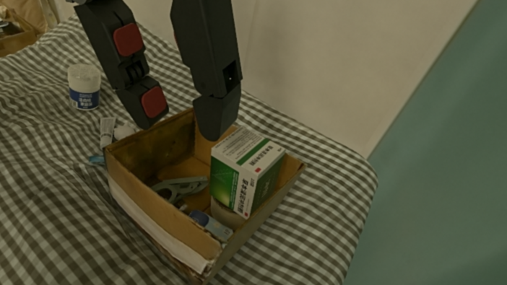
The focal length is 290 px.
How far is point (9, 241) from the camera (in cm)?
36.1
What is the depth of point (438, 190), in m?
0.592
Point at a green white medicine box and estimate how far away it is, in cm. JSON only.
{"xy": [247, 182], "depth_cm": 35.0}
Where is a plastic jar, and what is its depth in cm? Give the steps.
Position in the image: (89, 84)
Edges: (84, 64), (84, 110)
Size in pixels = 110 - 64 = 46 px
Real size ≈ 9.8 cm
Distance = focal length · real size / size in pixels = 290 · 9.8 / 46 = 61.8 cm
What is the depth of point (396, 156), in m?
0.561
